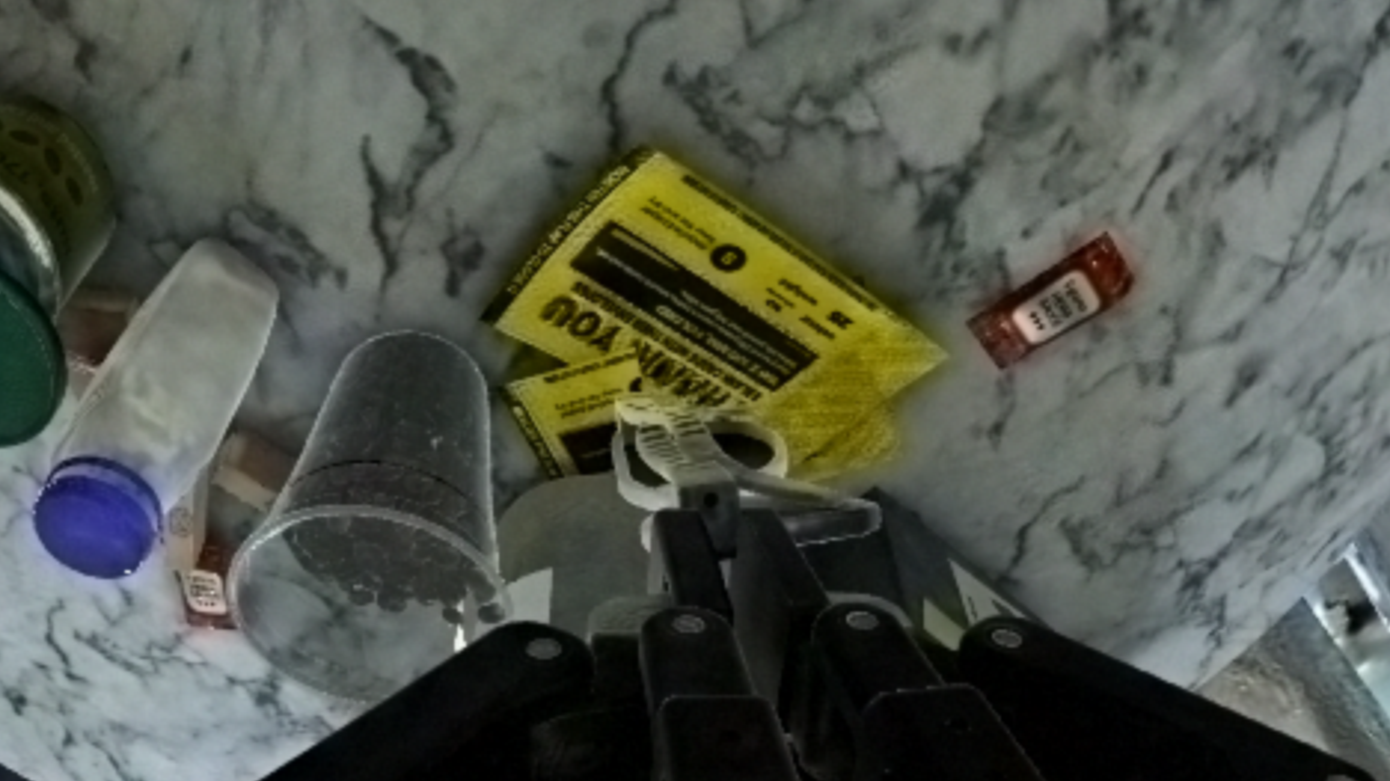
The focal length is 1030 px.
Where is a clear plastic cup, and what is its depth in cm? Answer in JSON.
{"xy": [331, 616], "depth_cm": 37.6}
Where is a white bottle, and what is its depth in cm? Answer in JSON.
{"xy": [200, 360], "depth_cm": 32.0}
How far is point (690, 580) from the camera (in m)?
0.141
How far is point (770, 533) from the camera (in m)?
0.157
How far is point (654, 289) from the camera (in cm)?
37.8
